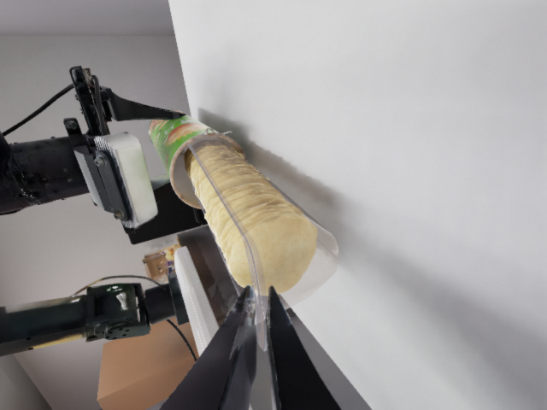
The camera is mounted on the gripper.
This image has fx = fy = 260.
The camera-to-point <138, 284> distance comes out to 18.6 inches.
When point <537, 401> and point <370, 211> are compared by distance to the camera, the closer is point <537, 401>.
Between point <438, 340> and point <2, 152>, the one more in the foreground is point <438, 340>.
